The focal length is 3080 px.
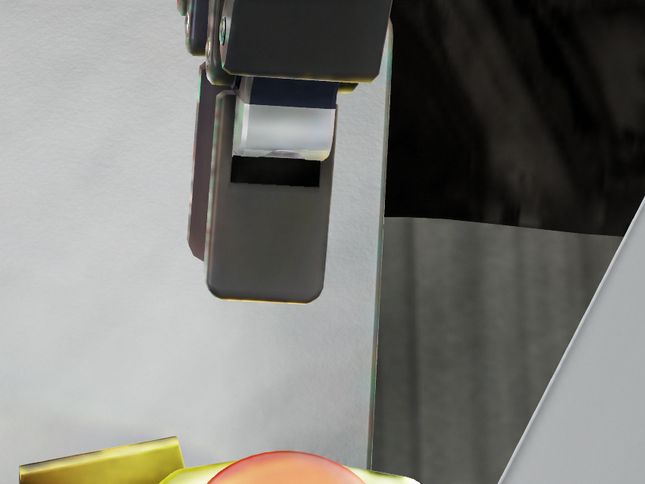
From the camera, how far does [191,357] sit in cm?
76.6

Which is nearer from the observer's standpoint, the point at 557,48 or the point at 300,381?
the point at 300,381

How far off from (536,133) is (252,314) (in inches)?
11.04

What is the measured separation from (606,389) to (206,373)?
0.45 metres

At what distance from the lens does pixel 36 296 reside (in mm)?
776

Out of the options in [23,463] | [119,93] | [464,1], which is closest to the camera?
[23,463]

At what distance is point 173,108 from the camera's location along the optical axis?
813mm

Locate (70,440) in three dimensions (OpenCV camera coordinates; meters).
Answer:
(-0.061, 0.048, 0.750)

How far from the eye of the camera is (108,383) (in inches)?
29.94

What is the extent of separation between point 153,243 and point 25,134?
49 mm

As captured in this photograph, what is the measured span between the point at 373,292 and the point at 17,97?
4.42 inches

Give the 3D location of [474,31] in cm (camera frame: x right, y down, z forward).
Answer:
(4.9, -6.8, 99.9)

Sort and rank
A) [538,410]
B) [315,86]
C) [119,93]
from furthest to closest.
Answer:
[119,93] → [315,86] → [538,410]

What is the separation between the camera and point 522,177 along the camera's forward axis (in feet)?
3.45

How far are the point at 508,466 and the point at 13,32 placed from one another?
53.3 centimetres

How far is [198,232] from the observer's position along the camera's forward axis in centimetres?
58.9

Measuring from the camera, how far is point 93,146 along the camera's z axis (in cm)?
80.5

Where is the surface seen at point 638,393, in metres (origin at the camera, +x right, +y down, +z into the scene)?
(0.032, 0.015, 0.314)

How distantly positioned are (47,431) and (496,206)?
342 mm

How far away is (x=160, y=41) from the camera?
827 mm

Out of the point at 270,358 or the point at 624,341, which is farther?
the point at 270,358

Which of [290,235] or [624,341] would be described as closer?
[624,341]

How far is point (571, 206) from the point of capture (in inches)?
41.70
